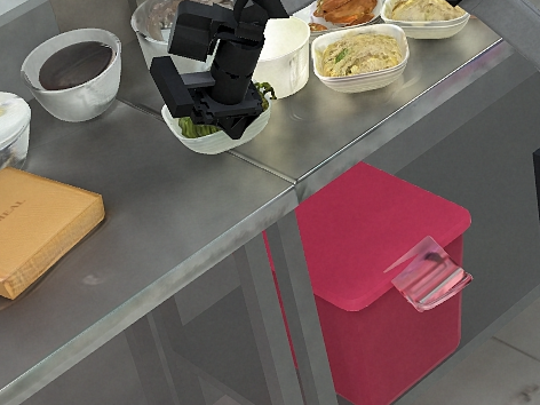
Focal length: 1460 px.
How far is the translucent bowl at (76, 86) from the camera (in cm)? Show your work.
Real span ~ 15.7 cm
Edges: (20, 74), (119, 74)
Apparent span = 119 - 20 = 99 px
Depth = focal length * real span / apparent span = 1460 * 15.7 / 99 = 231.5 cm
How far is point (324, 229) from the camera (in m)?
2.523
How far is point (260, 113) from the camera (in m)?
2.002
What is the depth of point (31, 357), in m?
1.901
